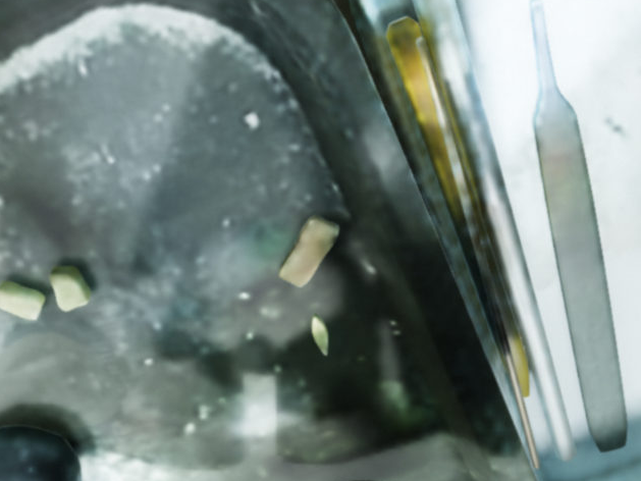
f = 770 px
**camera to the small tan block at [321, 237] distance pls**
20.7 centimeters

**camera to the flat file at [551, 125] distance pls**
20.1 centimeters

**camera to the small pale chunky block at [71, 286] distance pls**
20.7 centimeters

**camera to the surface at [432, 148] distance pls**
19.8 centimeters

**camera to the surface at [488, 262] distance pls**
21.1 centimeters

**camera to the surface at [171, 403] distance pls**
22.9 centimeters

